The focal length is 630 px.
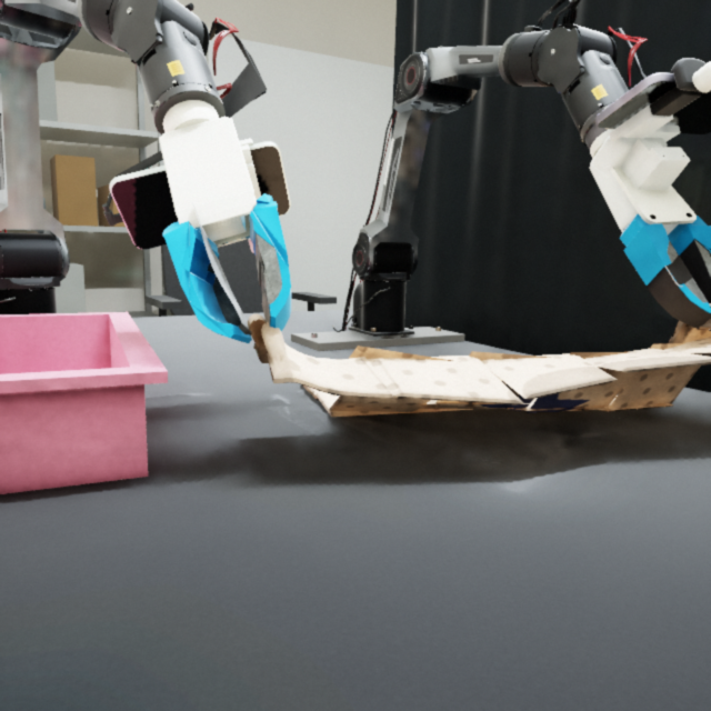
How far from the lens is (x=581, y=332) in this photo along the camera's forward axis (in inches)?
34.92

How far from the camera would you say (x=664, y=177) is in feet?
1.91

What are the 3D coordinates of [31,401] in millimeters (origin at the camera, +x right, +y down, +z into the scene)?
(-207, 29, 402)

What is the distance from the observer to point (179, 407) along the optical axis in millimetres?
626

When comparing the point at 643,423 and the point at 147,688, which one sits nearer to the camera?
the point at 147,688

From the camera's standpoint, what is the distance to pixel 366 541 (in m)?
0.35

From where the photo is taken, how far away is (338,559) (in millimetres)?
330

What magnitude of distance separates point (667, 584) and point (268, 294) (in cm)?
29.6

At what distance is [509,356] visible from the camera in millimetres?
506

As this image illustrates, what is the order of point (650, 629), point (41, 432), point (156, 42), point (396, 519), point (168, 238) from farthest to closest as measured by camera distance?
point (156, 42)
point (168, 238)
point (41, 432)
point (396, 519)
point (650, 629)

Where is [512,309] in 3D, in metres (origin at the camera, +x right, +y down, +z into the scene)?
(0.249, -0.073, 0.996)

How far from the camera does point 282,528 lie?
36.4cm

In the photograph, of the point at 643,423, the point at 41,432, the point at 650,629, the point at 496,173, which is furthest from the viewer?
the point at 496,173

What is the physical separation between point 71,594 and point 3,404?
0.522ft

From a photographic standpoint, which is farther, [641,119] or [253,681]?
[641,119]

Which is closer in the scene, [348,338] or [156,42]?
[156,42]

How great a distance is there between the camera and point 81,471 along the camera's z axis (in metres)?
0.42

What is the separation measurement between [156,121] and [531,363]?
1.173ft

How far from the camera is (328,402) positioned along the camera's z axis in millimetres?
629

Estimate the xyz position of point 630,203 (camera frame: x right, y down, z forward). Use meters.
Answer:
(0.257, -0.142, 0.588)

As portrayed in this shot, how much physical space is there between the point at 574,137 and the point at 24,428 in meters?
0.78

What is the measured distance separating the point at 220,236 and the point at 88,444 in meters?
0.18

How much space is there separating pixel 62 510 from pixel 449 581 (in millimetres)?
236
